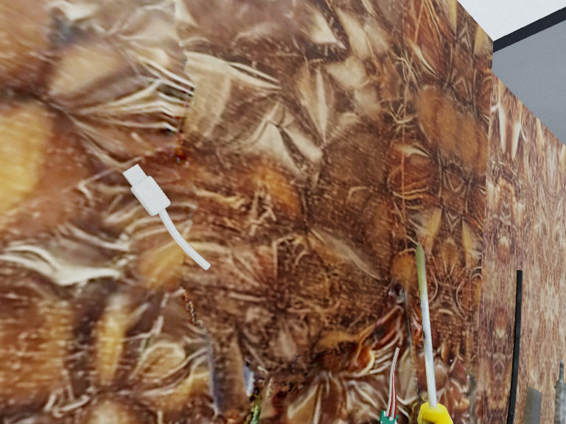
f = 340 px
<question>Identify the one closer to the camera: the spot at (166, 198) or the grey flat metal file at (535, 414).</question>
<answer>The spot at (166, 198)</answer>
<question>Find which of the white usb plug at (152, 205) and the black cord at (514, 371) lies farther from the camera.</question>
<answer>The black cord</answer>
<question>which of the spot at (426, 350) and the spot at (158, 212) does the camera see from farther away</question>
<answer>The spot at (426, 350)</answer>
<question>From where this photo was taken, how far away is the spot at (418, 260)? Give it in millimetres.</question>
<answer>217 mm</answer>
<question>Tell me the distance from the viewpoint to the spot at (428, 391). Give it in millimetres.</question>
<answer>210 mm</answer>
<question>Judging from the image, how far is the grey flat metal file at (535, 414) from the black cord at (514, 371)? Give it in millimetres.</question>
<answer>59 mm</answer>
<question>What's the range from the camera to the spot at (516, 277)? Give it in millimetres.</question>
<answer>364 mm</answer>
